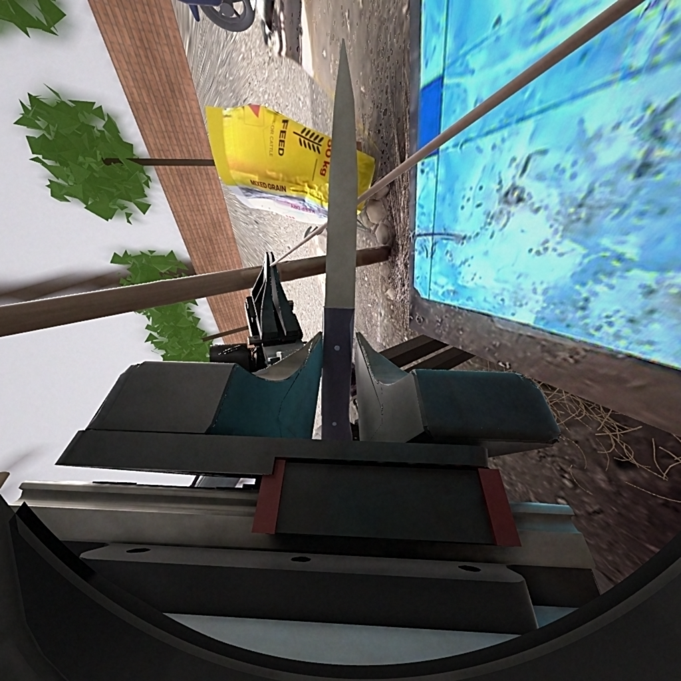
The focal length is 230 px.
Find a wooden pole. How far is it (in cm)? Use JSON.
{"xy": [160, 296], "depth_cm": 62.7}
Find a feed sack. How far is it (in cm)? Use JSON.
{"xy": [294, 153], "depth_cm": 84.3}
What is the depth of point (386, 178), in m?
0.106
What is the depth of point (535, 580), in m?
0.028
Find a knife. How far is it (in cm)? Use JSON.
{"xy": [344, 183], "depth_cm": 12.4}
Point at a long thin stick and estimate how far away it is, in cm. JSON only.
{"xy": [544, 64], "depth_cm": 5.6}
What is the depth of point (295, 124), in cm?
85.5
